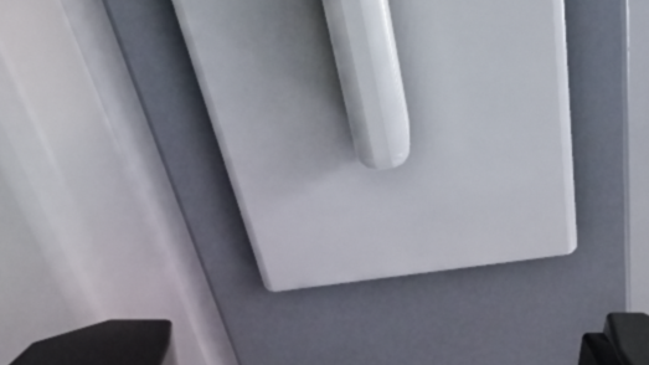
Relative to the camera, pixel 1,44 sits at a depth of 9.5 cm.
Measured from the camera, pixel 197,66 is 10.1 cm away.
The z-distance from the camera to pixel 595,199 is 11.2 cm.
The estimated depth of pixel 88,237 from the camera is 10.9 cm.
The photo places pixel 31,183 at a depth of 10.1 cm.
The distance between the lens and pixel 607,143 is 10.7 cm.
